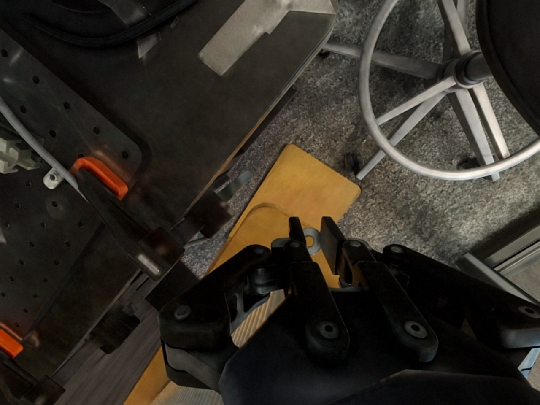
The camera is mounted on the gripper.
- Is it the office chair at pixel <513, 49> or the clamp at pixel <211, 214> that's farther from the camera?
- the clamp
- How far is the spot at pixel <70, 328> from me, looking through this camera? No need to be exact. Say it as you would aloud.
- twenty-six centimetres
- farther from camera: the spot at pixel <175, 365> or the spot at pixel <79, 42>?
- the spot at pixel <79, 42>
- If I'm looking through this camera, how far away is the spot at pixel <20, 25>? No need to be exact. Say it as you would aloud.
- eighteen centimetres
